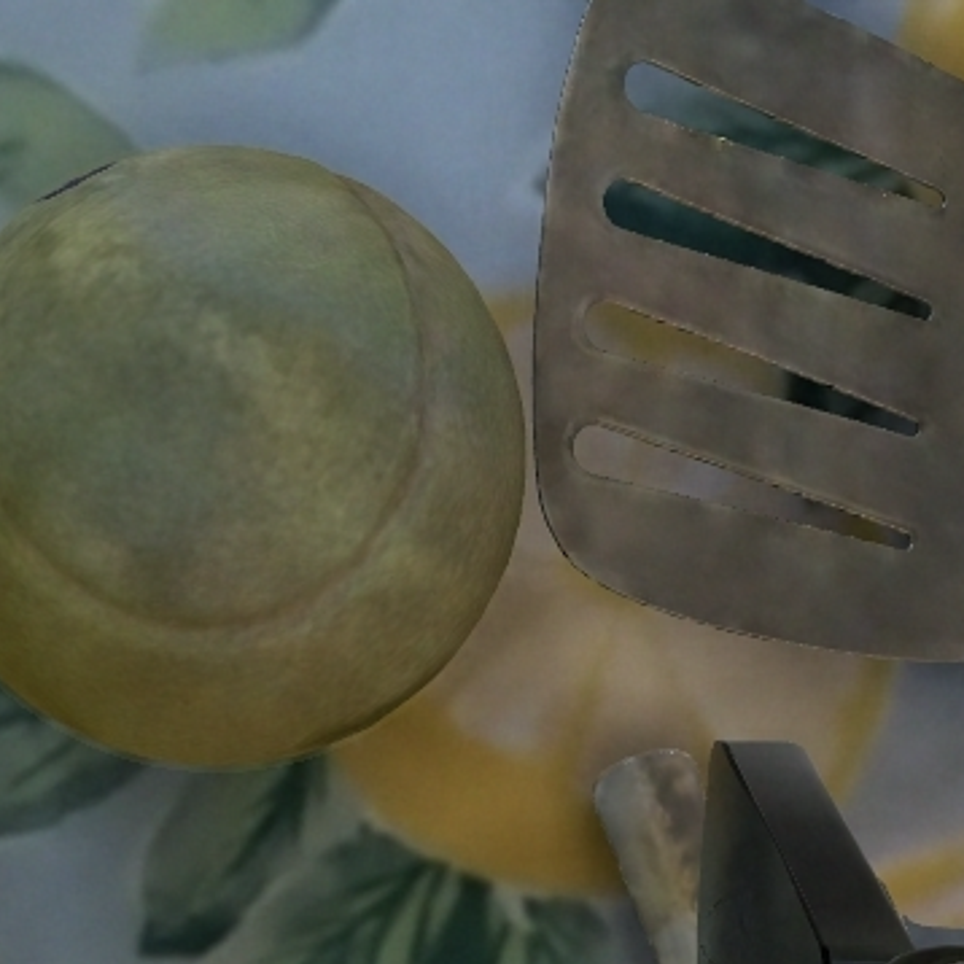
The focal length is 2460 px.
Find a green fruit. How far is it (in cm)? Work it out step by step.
Location: (144, 386)
Opposite edges: (215, 138), (215, 772)
Apparent size = 772 − 138 = 634 px
Actual size ≈ 6.5 cm
Distance from the camera = focal length × actual size / apparent size = 2460 × 6.5 / 634 = 25.2 cm
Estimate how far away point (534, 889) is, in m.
0.313
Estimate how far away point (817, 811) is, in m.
0.177
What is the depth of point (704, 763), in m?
0.310
